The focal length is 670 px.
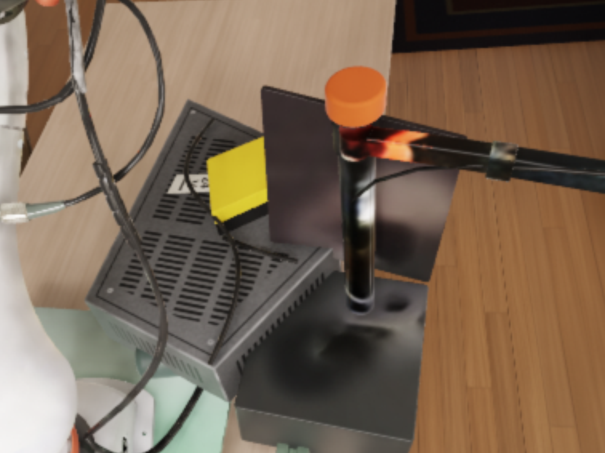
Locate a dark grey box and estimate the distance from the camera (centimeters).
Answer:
[308, 400], 71.6 centimeters

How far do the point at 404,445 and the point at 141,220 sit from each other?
0.419 metres

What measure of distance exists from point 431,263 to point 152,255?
0.332m

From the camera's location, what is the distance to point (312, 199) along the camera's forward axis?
0.729 m

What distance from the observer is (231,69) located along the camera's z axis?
1267 mm

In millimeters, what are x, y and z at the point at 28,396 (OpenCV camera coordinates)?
(-179, 110, 414)

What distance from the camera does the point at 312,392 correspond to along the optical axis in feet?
2.368

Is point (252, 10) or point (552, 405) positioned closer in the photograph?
point (252, 10)

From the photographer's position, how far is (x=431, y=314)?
1.724 metres

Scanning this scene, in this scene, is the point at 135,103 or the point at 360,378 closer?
the point at 360,378

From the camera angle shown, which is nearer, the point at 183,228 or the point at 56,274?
the point at 183,228

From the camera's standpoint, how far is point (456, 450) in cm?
150.3

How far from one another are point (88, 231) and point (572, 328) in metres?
1.199

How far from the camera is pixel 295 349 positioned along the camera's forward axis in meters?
0.755

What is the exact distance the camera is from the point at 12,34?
1.431 feet

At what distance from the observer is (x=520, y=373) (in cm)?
160.8

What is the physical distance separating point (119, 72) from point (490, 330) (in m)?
1.067

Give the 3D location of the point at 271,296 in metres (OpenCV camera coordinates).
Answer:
(-0.036, 0.080, 0.754)
